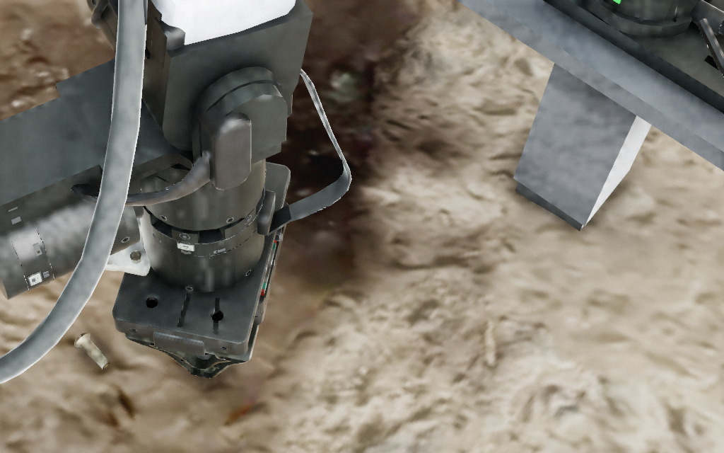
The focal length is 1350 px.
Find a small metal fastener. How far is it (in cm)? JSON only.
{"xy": [104, 362], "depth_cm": 71.6}
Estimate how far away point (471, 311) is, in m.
0.76
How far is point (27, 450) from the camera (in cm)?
69.4
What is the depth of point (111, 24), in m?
0.50
